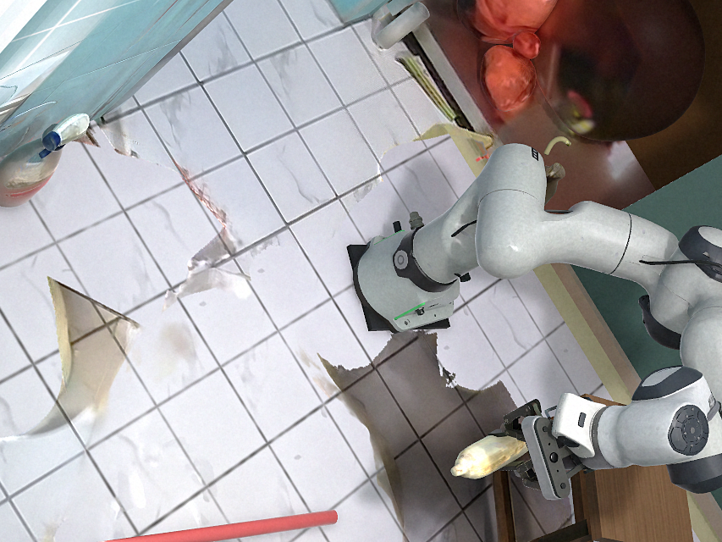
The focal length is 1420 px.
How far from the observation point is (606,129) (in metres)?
2.90

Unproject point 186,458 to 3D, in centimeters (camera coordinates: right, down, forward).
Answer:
(-27.3, 29.3, 221.8)

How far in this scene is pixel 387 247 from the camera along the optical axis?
2.56 meters

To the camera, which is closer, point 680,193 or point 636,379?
point 680,193

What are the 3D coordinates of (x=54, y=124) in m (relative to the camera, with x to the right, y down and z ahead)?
(-0.450, -0.215, 2.087)

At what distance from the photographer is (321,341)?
248.6 cm

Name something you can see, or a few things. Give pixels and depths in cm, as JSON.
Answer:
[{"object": "red broom", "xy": [251, 530], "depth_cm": 219.8}, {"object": "spray bottle", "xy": [18, 184], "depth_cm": 212.8}]

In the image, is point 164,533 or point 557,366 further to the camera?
point 557,366

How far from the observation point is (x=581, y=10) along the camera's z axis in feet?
9.20

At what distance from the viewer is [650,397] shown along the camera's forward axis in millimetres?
1955

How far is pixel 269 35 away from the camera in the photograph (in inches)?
106.39

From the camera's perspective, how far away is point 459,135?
2.91 meters

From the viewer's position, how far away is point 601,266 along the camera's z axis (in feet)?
7.79

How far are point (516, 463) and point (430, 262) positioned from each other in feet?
1.49

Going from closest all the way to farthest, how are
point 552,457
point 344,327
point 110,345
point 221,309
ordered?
1. point 552,457
2. point 110,345
3. point 221,309
4. point 344,327

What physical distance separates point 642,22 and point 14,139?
1.27 meters

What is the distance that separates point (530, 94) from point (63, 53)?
1261 mm

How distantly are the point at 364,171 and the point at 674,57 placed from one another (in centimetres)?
65.4
